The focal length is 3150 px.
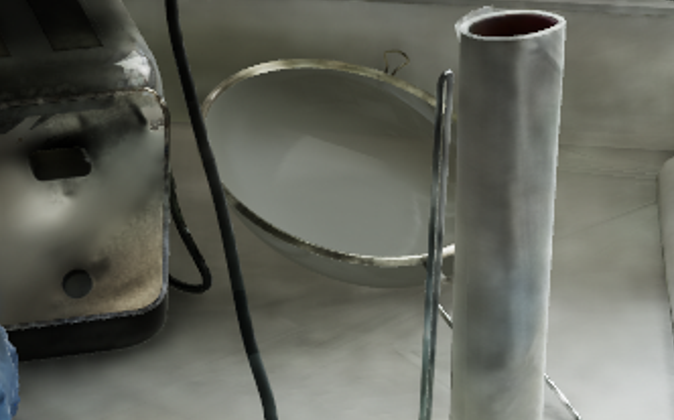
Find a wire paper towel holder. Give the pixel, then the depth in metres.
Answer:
(439,163), 1.709 metres

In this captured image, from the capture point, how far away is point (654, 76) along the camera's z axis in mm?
2117

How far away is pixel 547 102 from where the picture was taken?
64.27 inches

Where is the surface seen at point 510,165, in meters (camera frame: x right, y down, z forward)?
(0.090, -0.023, 1.639)

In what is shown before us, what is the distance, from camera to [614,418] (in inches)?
72.20

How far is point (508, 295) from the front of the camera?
167.5cm

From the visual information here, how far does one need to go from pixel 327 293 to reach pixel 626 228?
21.4cm

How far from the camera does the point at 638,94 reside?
2125 millimetres

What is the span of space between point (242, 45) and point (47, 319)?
343mm

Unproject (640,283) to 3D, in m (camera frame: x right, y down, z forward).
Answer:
(0.189, 0.046, 1.970)

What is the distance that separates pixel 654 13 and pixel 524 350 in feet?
1.534

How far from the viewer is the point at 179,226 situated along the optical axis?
6.270 feet

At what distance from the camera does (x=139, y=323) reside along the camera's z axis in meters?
1.868

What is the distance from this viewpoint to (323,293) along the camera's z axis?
6.368 ft
